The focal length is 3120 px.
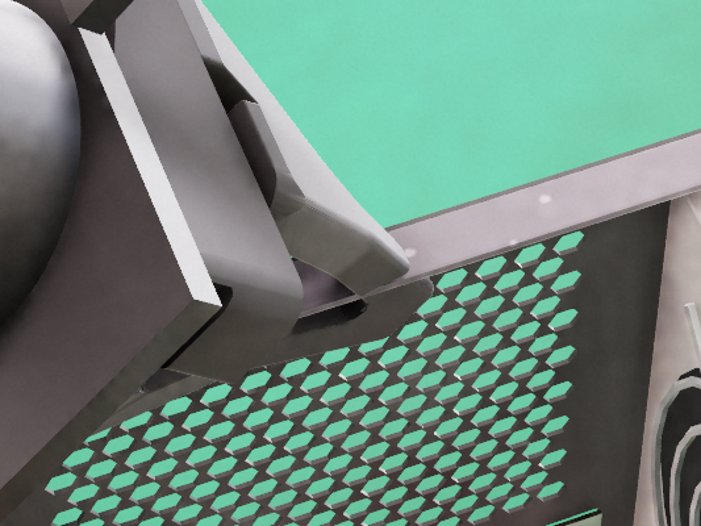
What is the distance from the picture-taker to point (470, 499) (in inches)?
28.73

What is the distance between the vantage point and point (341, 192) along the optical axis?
513mm

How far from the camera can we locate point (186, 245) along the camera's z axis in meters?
0.45

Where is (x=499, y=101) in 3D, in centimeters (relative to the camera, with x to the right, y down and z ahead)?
(3.8, -4.1, 80.1)

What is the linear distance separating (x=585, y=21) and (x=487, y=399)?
0.787ft

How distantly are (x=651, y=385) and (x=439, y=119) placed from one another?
0.650 feet

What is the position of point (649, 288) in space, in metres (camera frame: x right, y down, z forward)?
(0.056, 0.005, 0.588)

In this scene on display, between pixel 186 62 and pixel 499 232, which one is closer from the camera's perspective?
pixel 186 62

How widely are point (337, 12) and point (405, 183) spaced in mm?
59

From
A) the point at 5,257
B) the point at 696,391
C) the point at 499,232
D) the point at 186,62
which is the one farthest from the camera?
the point at 696,391

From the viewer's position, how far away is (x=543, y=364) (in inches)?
23.43

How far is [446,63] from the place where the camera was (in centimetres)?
80.9

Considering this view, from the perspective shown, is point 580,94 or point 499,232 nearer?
point 499,232

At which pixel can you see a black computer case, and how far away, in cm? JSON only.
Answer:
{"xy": [656, 357], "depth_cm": 60.3}

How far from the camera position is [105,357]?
0.45m

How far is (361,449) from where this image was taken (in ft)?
1.95

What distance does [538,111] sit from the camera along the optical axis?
799mm

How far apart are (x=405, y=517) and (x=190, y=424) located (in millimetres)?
131
